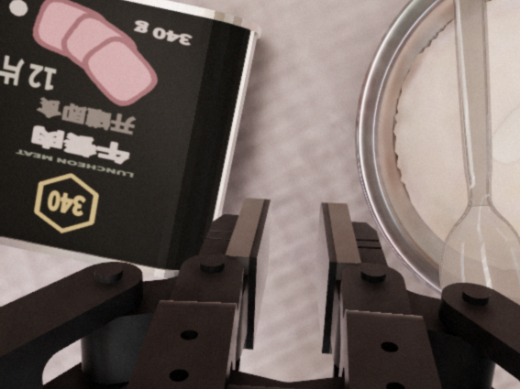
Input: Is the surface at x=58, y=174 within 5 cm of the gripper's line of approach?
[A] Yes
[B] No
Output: B
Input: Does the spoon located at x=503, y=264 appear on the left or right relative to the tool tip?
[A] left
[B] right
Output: B
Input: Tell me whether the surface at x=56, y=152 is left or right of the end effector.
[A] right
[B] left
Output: B
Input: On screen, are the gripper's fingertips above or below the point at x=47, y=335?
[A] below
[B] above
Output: B
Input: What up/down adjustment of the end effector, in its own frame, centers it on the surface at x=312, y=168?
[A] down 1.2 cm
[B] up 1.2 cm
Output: A
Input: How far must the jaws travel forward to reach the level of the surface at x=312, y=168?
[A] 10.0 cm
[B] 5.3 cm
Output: A
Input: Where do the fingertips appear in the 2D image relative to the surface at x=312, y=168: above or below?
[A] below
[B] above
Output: A
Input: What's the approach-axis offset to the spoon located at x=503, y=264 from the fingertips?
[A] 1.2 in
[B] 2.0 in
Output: B
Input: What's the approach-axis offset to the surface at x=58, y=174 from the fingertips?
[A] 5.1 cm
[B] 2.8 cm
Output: A
